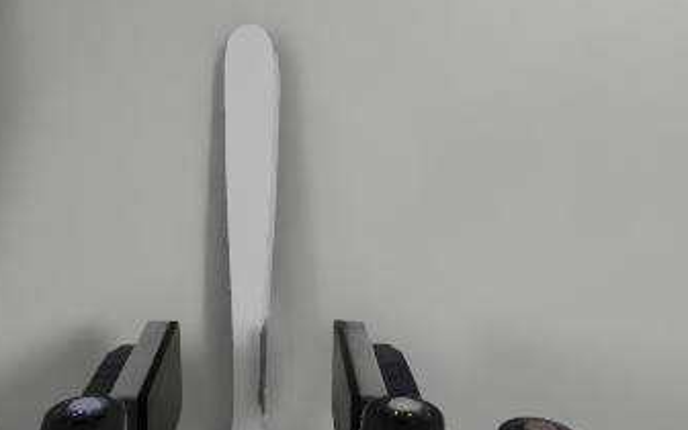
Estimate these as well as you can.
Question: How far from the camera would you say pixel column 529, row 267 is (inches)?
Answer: Depth: 7.1in.

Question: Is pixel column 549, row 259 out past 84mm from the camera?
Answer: yes

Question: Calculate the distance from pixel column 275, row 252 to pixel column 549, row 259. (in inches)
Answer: That's roughly 2.8in.

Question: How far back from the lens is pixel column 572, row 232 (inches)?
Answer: Pixel column 572, row 232 sits about 7.1in away.

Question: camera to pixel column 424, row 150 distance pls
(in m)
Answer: Estimated at 0.172m.

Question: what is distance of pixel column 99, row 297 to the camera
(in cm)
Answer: I'd estimate 17.3cm.

